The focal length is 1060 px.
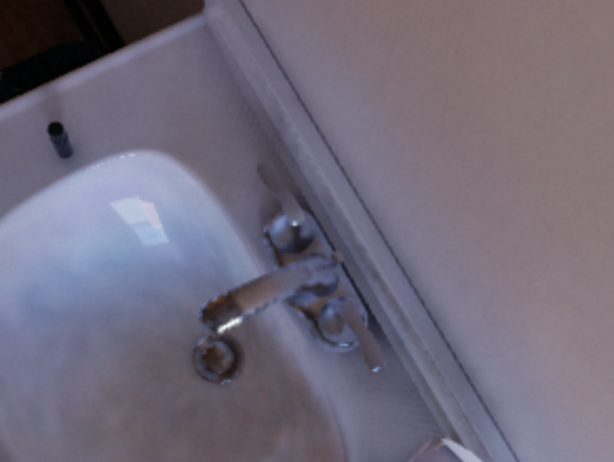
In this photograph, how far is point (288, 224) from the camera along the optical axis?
1.006 metres

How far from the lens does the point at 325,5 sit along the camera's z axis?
2.784 feet

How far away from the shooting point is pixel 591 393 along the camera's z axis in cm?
72.8

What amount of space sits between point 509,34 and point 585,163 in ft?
0.277

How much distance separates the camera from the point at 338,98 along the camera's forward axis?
3.048ft

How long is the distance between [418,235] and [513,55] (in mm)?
318

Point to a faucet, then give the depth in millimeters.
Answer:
[307, 296], 1033 millimeters

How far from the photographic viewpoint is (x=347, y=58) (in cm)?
86.1

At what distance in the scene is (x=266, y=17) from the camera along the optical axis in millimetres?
1012

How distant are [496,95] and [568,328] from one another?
0.173m

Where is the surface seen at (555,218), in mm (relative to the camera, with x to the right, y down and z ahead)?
(154, -8, 653)

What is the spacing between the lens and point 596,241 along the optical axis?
2.032 ft

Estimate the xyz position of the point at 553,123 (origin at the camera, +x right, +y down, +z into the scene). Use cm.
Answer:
(14.0, -6.1, 60.0)

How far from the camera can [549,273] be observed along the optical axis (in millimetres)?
699
